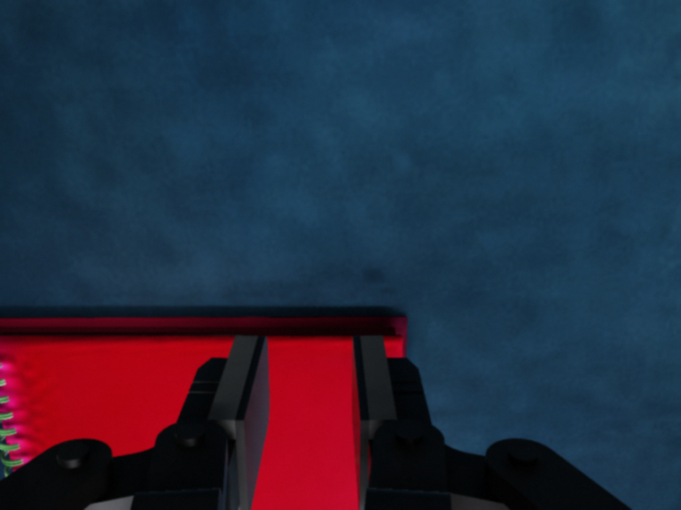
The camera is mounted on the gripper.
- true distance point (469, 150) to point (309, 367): 0.106 m
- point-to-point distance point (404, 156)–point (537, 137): 0.049 m
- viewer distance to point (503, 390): 0.340 m
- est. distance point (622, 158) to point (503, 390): 0.111 m
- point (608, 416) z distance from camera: 0.347 m
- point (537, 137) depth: 0.287 m
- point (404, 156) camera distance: 0.290 m
